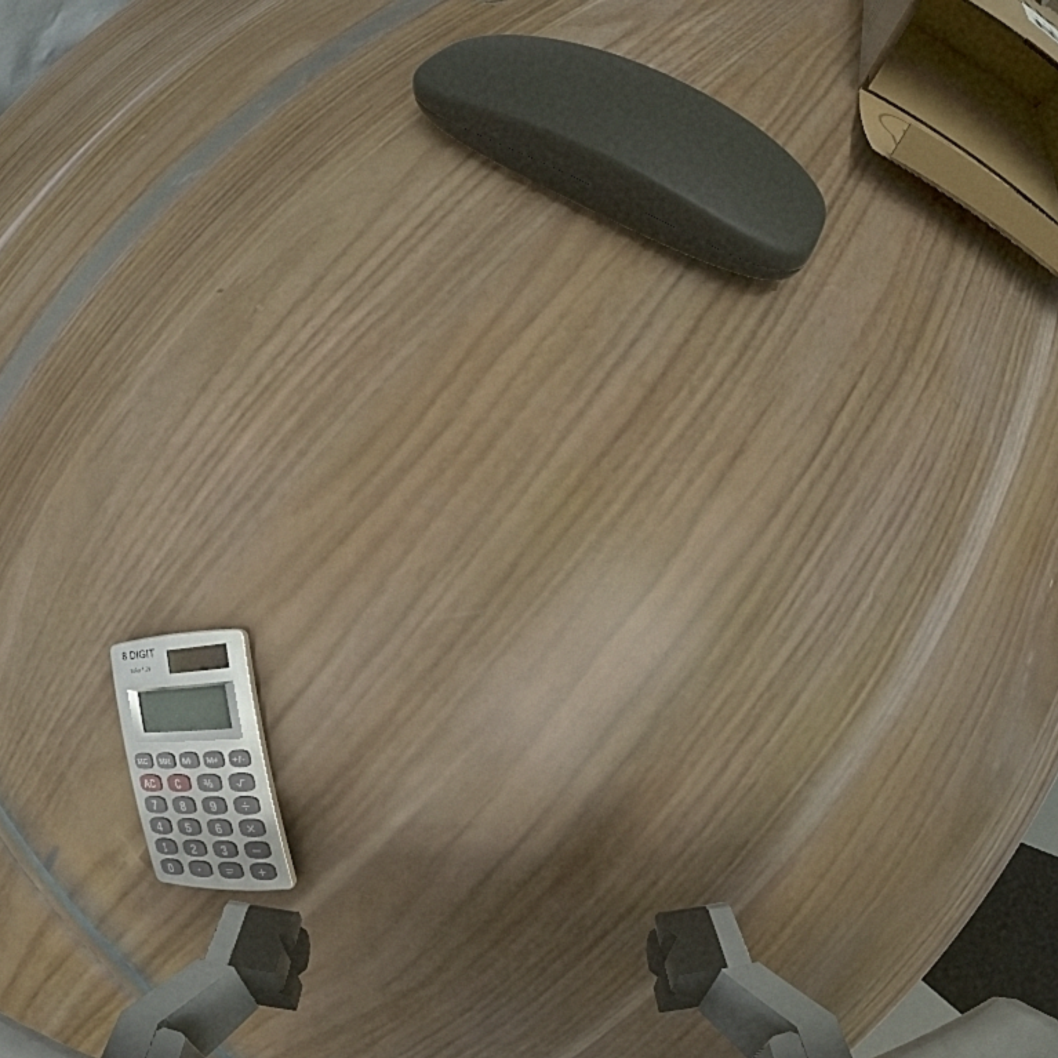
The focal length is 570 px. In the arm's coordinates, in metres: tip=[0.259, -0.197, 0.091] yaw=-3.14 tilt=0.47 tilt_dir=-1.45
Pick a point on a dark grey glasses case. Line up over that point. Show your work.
Dark grey glasses case: at (639, 152)
Where the gripper would land: (491, 832)
Offset right in the picture ~ 0.047 m
Offset up in the picture ~ 0.202 m
Picture right, in the arm's axes = (cos(yaw), sin(yaw)) = (cos(-3.14), sin(-3.14)) = (-1.000, -0.002)
Picture up, in the arm's axes = (-sin(yaw), cos(yaw)) = (0.002, -1.000)
Move = offset right * picture right + offset up * picture up = 0.047 * (-1.000, -0.002) + 0.202 * (0.002, -1.000) = (-0.047, -0.202) m
Target = tip + move = (0.259, -0.197) + (-0.047, -0.202) = (0.212, -0.399) m
Length of the move = sqrt((-0.047)**2 + (-0.202)**2) = 0.207 m
Lined up already (within 0.02 m)? 0.207 >= 0.02, so no
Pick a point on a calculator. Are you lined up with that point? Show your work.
Calculator: at (188, 704)
Where the gripper would land: (491, 832)
Offset right in the picture ~ -0.097 m
Offset up in the picture ~ 0.034 m
Picture right, in the arm's axes = (cos(yaw), sin(yaw)) = (cos(-3.14), sin(-3.14)) = (-1.000, -0.002)
Picture up, in the arm's axes = (-sin(yaw), cos(yaw)) = (0.002, -1.000)
Move = offset right * picture right + offset up * picture up = -0.097 * (-1.000, -0.002) + 0.034 * (0.002, -1.000) = (0.097, -0.034) m
Target = tip + move = (0.259, -0.197) + (0.097, -0.034) = (0.356, -0.231) m
Length of the move = sqrt(0.097**2 + (-0.034)**2) = 0.103 m
Lined up (within 0.02 m)? 0.103 >= 0.02, so no
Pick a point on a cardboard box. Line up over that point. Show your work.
Cardboard box: at (934, 91)
Where the gripper would land: (491, 832)
Offset right in the picture ~ 0.256 m
Offset up in the picture ~ 0.342 m
Picture right, in the arm's axes = (cos(yaw), sin(yaw)) = (cos(-3.14), sin(-3.14)) = (-1.000, -0.002)
Picture up, in the arm's axes = (-sin(yaw), cos(yaw)) = (0.002, -1.000)
Move = offset right * picture right + offset up * picture up = 0.256 * (-1.000, -0.002) + 0.342 * (0.002, -1.000) = (-0.255, -0.343) m
Target = tip + move = (0.259, -0.197) + (-0.255, -0.343) = (0.004, -0.540) m
Length of the move = sqrt((-0.255)**2 + (-0.343)**2) = 0.427 m
Lined up already (within 0.02 m)? 0.427 >= 0.02, so no
